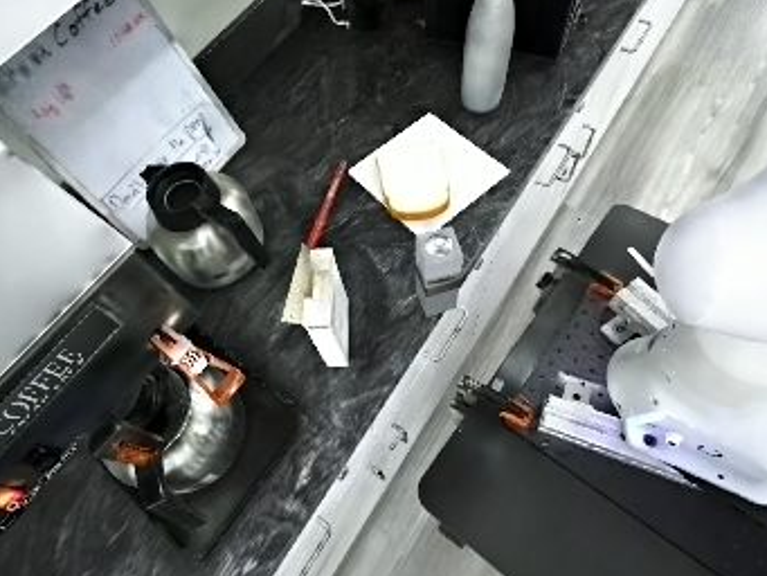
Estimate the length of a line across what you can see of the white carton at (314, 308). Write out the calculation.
Actual size ≈ 11.7 cm
Edge pixels: (314, 249), (314, 346)
Size in the image = 346 - 249 = 97 px
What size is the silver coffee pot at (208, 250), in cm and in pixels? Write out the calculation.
Actual size ≈ 19.6 cm
Edge pixels: (183, 162), (222, 287)
Size in the image = √((222 - 183)² + (287 - 162)²) = 131 px
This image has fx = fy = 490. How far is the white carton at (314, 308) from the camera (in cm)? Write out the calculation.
Distance = focal length × actual size / size in the image = 490 × 11.7 / 97 = 59.1 cm
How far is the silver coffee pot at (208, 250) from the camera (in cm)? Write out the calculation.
Distance = focal length × actual size / size in the image = 490 × 19.6 / 131 = 73.3 cm
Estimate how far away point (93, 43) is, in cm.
70.7
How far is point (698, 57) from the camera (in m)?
1.906
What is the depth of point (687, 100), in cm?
182.0
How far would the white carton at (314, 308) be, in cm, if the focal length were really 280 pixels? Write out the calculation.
Distance = focal length × actual size / size in the image = 280 × 11.7 / 97 = 33.8 cm
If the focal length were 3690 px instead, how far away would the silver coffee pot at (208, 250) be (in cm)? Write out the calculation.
Distance = focal length × actual size / size in the image = 3690 × 19.6 / 131 = 552.1 cm
